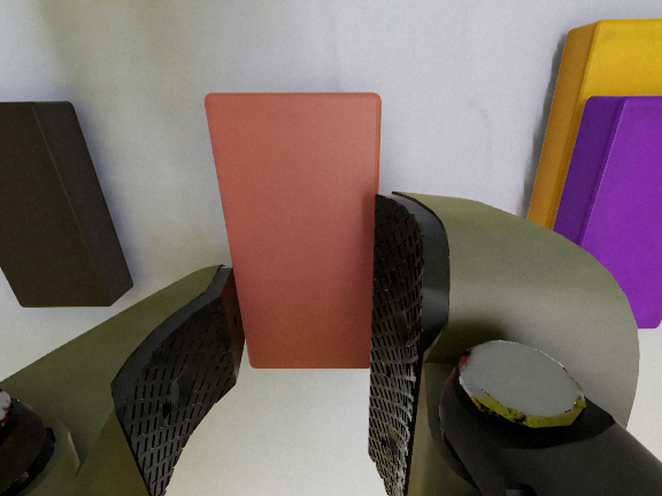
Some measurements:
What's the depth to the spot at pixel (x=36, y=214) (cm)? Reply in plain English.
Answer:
The camera sees the spot at pixel (x=36, y=214) at a depth of 9.7 centimeters.
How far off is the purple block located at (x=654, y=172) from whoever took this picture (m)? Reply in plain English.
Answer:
From where the picture was taken, the purple block located at (x=654, y=172) is about 0.069 meters away.
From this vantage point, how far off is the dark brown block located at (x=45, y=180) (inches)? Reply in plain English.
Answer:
Measured from the camera, the dark brown block located at (x=45, y=180) is 3.7 inches away.
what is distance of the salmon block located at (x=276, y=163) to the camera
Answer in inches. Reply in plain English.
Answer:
The distance between the lens and the salmon block located at (x=276, y=163) is 2.3 inches.
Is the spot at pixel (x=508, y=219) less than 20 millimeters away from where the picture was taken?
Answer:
no
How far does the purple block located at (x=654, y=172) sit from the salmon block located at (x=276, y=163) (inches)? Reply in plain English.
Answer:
The actual distance between the salmon block located at (x=276, y=163) and the purple block located at (x=654, y=172) is close to 3.2 inches.
